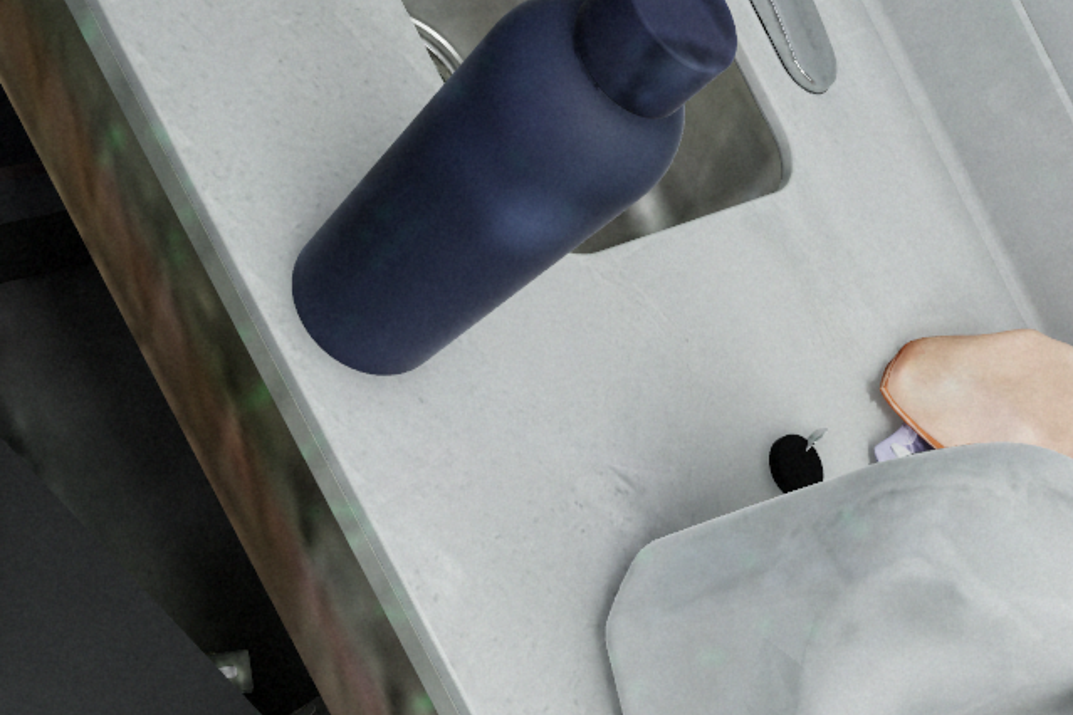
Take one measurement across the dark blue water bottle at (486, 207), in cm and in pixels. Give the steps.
True size ≈ 6.8 cm
Opposite edges: (414, 119), (540, 273)
Size in pixels = sqrt((540 - 414)^2 + (273 - 119)^2) = 199 px
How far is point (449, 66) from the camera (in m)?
0.736
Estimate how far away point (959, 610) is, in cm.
33.7
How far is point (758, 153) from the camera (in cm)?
73.8
